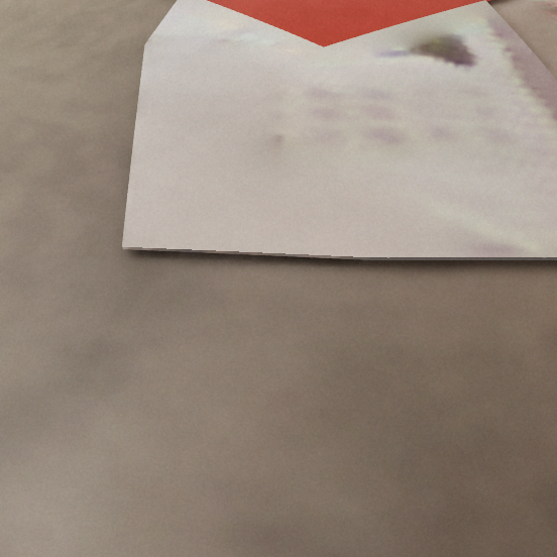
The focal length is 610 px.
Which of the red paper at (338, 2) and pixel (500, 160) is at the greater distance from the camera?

It would be the red paper at (338, 2).

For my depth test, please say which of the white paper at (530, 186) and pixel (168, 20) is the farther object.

Probably pixel (168, 20).

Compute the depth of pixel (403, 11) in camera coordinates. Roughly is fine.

It's about 0.22 m away.

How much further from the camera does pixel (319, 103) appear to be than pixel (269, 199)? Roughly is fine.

Estimated 0.03 m.

